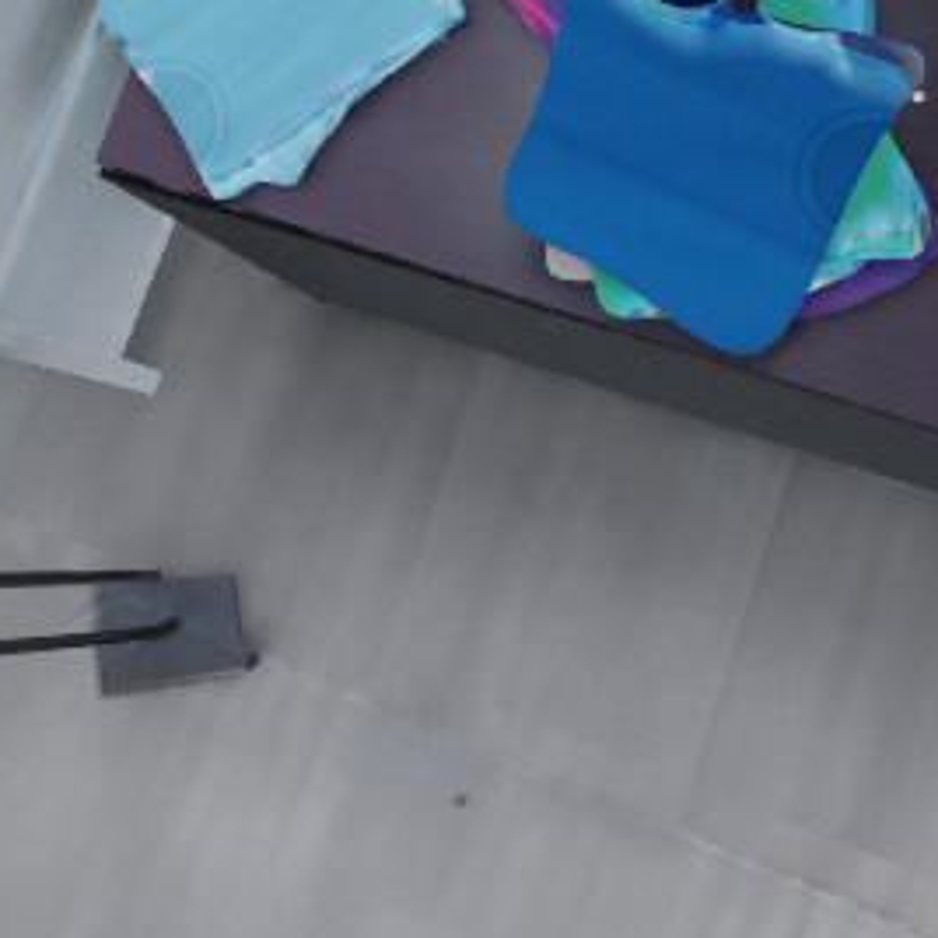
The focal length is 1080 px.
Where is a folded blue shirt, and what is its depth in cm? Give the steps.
Location: (631, 120)
Edge pixels: (535, 104), (846, 208)
Span in the image = sqrt((846 - 535)^2 + (208 - 104)^2) = 328 px
Real span: about 29.0 cm
Distance from the camera = focal length * real span / span in the image = 1080 * 29.0 / 328 = 95.5 cm
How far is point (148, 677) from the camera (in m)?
1.71
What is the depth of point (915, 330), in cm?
99.0
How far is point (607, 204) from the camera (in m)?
0.99
